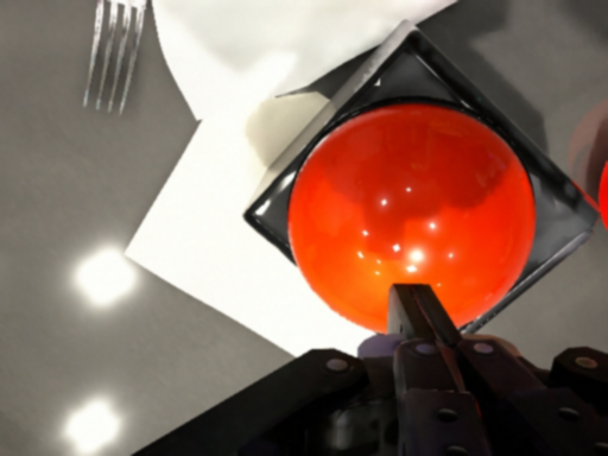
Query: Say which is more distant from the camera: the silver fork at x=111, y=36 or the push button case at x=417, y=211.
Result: the silver fork
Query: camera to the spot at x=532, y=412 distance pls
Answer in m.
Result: about 0.097m
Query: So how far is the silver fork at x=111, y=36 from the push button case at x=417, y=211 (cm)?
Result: about 18.9cm
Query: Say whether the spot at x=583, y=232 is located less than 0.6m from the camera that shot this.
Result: yes
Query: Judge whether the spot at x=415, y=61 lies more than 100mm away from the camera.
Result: yes
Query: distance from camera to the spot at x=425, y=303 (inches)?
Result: about 6.1in
